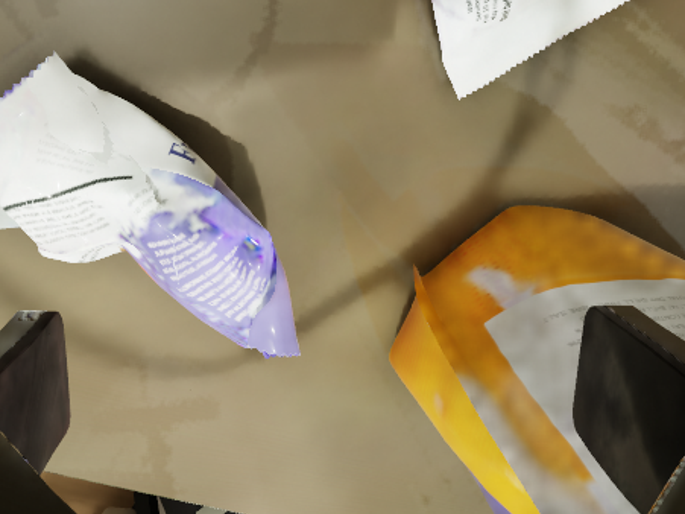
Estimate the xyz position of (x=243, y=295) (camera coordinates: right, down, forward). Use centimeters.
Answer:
(-2.7, 1.1, 20.5)

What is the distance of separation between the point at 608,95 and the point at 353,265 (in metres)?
0.108

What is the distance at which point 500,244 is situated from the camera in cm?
27.4

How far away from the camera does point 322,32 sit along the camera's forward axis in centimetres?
22.2

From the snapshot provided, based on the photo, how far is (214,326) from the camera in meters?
0.220

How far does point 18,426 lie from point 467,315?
0.183 metres

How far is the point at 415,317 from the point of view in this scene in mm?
288

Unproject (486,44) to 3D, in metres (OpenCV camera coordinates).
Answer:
(0.045, -0.066, 0.235)

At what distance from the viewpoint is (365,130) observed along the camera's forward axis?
24.5 centimetres

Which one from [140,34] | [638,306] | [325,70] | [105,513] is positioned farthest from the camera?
[105,513]

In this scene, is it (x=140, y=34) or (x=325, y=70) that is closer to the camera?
(x=140, y=34)

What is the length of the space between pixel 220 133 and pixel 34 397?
0.138 m

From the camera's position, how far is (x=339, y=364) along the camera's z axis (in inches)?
11.94

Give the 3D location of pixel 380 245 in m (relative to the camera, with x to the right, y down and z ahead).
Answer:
(0.014, -0.004, 0.275)

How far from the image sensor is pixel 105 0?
19.7 cm

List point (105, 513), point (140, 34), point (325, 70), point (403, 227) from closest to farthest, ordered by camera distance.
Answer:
point (140, 34) < point (325, 70) < point (403, 227) < point (105, 513)

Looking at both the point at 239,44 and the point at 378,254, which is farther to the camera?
the point at 378,254

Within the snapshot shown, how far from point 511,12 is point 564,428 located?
0.123m

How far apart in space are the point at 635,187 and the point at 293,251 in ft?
0.453

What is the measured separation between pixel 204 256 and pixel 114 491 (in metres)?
1.602

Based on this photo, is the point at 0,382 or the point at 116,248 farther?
the point at 116,248

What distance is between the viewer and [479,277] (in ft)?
0.883

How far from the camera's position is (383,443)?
341 mm
